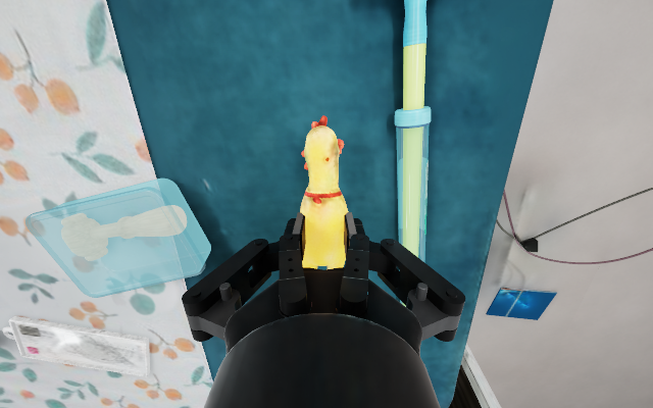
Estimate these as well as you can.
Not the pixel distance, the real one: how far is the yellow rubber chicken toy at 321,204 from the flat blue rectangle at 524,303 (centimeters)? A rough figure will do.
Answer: Approximately 146 centimeters
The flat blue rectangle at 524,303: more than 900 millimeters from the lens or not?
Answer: Yes
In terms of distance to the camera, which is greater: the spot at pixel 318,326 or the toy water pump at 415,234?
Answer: The toy water pump at 415,234
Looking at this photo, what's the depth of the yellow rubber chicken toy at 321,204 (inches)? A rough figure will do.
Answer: Approximately 8 inches
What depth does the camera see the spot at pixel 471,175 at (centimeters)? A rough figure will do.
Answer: Approximately 26 centimeters
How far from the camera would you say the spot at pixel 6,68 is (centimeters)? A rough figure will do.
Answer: Approximately 22 centimeters
